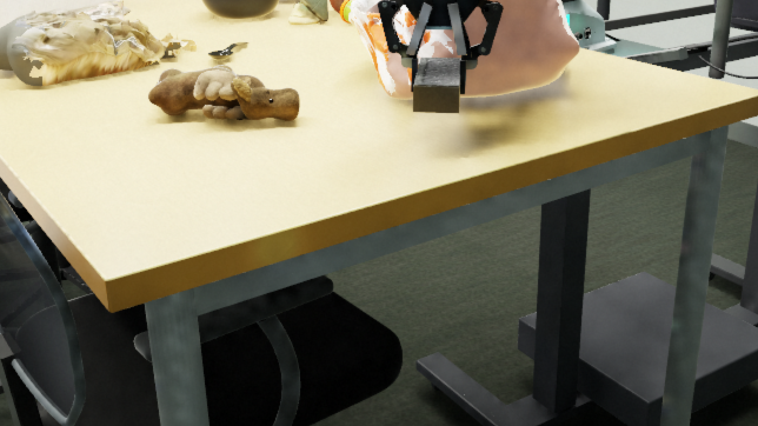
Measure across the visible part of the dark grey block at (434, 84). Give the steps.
Physical size ≈ 5.0 cm
Opposite edges: (413, 84), (460, 85)
Apparent size = √((460 − 413)² + (85 − 84)²) = 47 px
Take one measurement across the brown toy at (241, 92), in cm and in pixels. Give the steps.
Physical size ≈ 18.6 cm
Opposite edges: (149, 91), (298, 93)
Apparent size = √((298 − 149)² + (93 − 91)²) = 149 px
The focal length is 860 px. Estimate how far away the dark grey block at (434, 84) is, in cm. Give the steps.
Depth = focal length × physical size / apparent size = 860 × 5.0 / 47 = 91.5 cm
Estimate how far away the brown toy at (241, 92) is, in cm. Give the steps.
Depth = focal length × physical size / apparent size = 860 × 18.6 / 149 = 107.4 cm
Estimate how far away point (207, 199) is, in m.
0.846
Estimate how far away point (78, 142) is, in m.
1.010
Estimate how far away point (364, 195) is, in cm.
85.0
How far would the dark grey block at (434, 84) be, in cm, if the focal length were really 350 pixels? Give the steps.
Depth = focal length × physical size / apparent size = 350 × 5.0 / 47 = 37.2 cm
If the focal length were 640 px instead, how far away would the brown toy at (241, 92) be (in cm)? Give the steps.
Depth = focal length × physical size / apparent size = 640 × 18.6 / 149 = 79.9 cm
